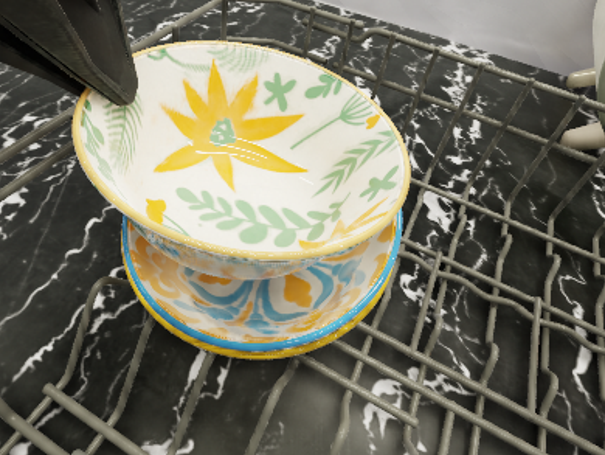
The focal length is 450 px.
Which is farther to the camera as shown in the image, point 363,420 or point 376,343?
point 376,343

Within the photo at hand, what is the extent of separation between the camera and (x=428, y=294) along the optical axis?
0.269 meters

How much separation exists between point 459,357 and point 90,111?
0.734 ft

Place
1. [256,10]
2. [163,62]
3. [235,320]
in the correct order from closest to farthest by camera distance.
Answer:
[163,62] → [235,320] → [256,10]

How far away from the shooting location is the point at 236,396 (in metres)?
0.228

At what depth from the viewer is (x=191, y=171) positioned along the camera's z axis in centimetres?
19.7

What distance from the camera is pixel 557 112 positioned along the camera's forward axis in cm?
45.2

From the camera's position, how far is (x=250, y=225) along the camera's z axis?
186 mm

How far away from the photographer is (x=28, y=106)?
12.75 inches

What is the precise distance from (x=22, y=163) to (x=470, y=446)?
0.306m

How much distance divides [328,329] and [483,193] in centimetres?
23.3

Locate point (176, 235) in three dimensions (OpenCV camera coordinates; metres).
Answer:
(-0.035, 0.001, 0.120)

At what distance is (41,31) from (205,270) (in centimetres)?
8.8

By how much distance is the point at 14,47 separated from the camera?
125 mm

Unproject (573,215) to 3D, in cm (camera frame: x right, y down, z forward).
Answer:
(20.0, -1.4, 35.6)

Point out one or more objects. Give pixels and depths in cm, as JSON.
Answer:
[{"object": "cream bowl", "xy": [194, 170], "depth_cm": 19.9}]

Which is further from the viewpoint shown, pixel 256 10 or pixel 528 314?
pixel 256 10

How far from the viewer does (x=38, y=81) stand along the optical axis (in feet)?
1.130
